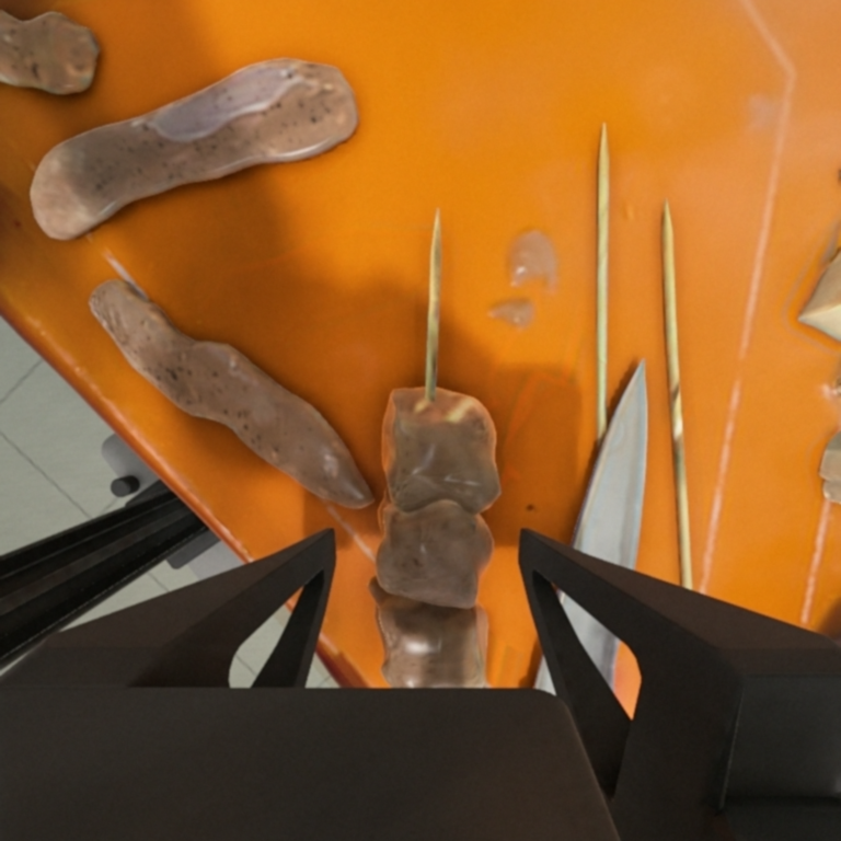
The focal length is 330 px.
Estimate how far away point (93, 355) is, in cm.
13.7
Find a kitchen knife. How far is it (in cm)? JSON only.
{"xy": [618, 492], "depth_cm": 13.6}
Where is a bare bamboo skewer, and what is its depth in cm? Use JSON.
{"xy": [675, 389], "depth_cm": 13.4}
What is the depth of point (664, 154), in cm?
13.0
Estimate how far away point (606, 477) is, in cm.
13.5
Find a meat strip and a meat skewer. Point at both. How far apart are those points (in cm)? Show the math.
Meat strip: pixel (301, 106), depth ≈ 12.2 cm
Meat skewer: pixel (437, 613), depth ≈ 11.2 cm
Difference across the image ≈ 18.8 cm
Depth difference = 12.2 - 11.2 = 1.0 cm
Distance = sqrt(difference across the image^2 + depth difference^2) = sqrt(18.8^2 + 1.0^2) = 18.8 cm
